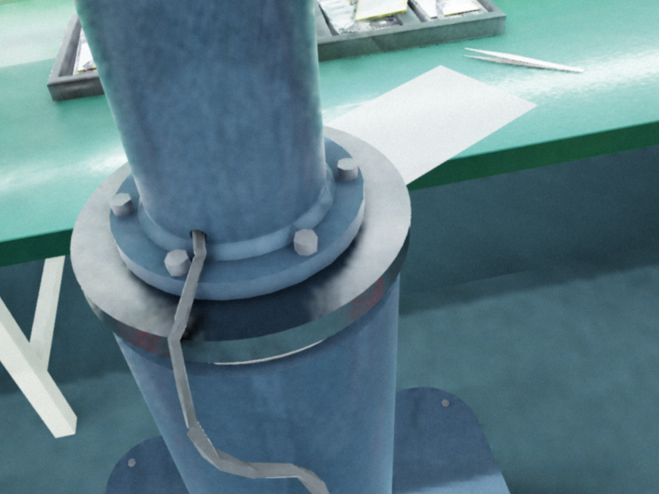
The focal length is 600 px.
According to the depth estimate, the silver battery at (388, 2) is 0.718 metres from the camera.
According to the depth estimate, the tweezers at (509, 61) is 0.643 metres from the camera.
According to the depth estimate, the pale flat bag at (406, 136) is 0.552 metres from the camera.
